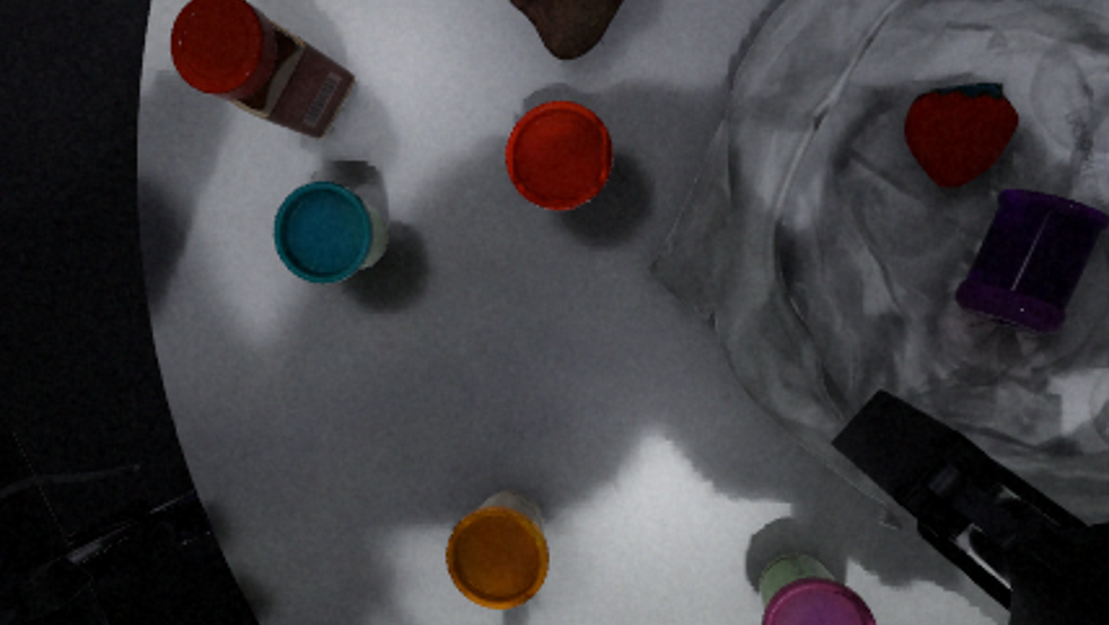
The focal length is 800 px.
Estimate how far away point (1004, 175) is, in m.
0.393
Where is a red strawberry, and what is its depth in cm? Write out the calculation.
Position in the image: (960, 125)
Endpoints: (940, 88), (984, 170)
Size in pixels = sqrt((984 - 940)**2 + (170 - 88)**2) = 93 px
Physical size ~ 4.3 cm
Depth = focal length * physical size / size in pixels = 800 * 4.3 / 93 = 37.0 cm
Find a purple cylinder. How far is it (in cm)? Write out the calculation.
Position in the image: (1040, 255)
Endpoints: (1003, 326), (1060, 197)
Size in pixels = sqrt((1060 - 1003)**2 + (326 - 197)**2) = 141 px
Physical size ~ 6.2 cm
Depth = focal length * physical size / size in pixels = 800 * 6.2 / 141 = 35.2 cm
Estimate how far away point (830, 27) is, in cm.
35.3
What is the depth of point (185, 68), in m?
0.349
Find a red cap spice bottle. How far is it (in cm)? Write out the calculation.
Position in the image: (304, 81)
Endpoints: (276, 124), (315, 46)
Size in pixels = sqrt((315 - 276)**2 + (124 - 46)**2) = 87 px
Physical size ~ 4.2 cm
Depth = focal length * physical size / size in pixels = 800 * 4.2 / 87 = 38.6 cm
